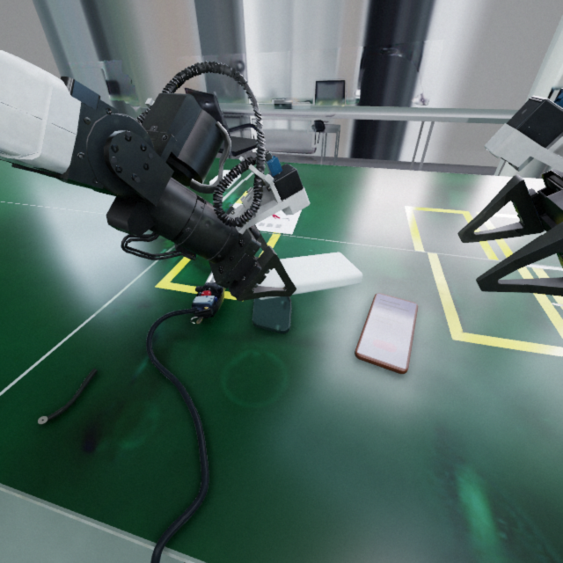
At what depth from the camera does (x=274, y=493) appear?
0.944 feet

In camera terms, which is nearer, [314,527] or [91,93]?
[91,93]

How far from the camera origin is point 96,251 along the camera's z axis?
2.183ft

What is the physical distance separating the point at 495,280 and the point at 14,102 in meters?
0.364

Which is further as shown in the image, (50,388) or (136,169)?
(50,388)

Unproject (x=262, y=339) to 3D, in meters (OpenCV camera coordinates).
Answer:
(-0.029, 0.091, 0.448)

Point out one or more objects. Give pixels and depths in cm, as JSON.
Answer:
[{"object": "phone", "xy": [388, 315], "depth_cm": 47.6}]

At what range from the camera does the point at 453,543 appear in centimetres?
25.7

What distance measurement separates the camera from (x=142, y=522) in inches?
10.61

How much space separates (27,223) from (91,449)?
2.470ft

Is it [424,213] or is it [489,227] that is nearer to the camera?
[489,227]

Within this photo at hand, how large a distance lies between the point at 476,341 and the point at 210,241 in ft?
1.377

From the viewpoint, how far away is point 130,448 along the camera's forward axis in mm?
322

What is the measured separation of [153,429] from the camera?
1.110 feet

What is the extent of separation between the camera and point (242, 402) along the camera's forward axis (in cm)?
36.5

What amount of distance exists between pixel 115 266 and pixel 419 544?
0.653 metres

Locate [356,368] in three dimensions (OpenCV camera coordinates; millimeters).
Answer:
(106, 122, 405)

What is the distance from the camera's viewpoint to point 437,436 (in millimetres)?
330
